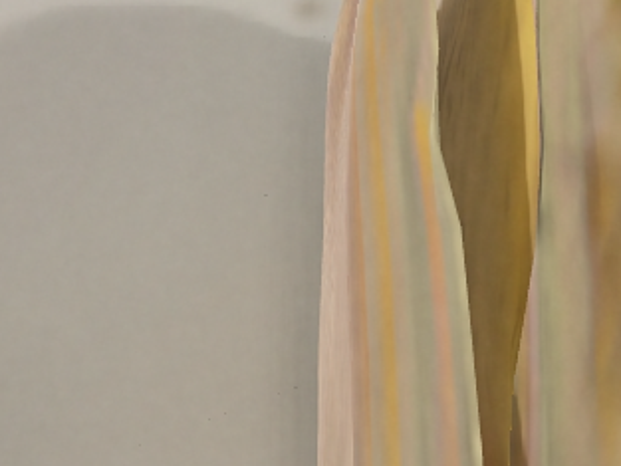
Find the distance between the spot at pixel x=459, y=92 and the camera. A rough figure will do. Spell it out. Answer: Four inches.
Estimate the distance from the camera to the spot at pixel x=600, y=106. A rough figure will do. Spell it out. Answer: Two inches.
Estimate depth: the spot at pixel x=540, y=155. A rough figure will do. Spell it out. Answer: Two inches.
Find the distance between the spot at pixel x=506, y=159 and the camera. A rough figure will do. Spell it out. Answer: Three inches.
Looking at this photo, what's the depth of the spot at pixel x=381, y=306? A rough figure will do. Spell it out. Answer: Two inches.
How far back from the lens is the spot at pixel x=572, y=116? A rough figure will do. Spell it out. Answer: Two inches.
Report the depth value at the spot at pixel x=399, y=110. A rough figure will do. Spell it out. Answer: Two inches.
